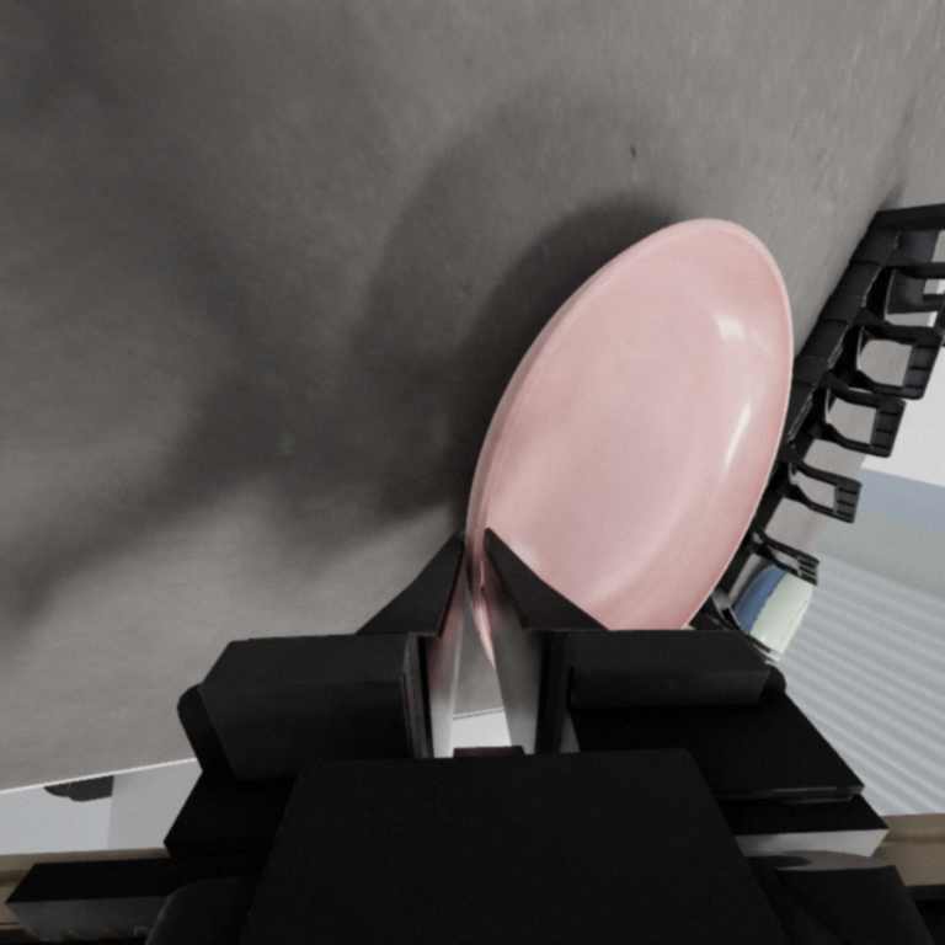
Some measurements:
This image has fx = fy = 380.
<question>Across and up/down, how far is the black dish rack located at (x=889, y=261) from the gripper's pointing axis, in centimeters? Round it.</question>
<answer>36 centimeters right / 11 centimeters up</answer>
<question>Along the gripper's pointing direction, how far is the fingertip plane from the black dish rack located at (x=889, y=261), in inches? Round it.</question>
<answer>around 10 inches</answer>
